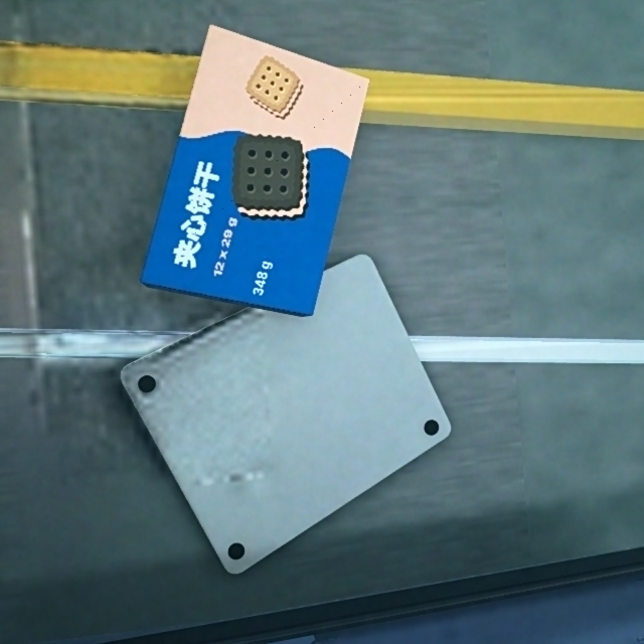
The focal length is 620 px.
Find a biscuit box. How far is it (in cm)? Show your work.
Position in the image: (227, 172)
Endpoints: (225, 301), (292, 52)
Size in pixels = √((292 - 225)² + (301 - 52)²) = 258 px
True size ≈ 21.3 cm
Distance = focal length × true size / size in pixels = 620 × 21.3 / 258 = 51.2 cm
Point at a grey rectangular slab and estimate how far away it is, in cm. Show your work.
Position in the image: (309, 421)
Endpoints: (173, 474), (411, 342)
Size in pixels = √((411 - 173)² + (474 - 342)²) = 272 px
True size ≈ 24.6 cm
Distance = focal length × true size / size in pixels = 620 × 24.6 / 272 = 56.1 cm
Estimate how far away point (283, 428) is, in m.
0.556
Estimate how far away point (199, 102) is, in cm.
49.3
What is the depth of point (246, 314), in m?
0.549
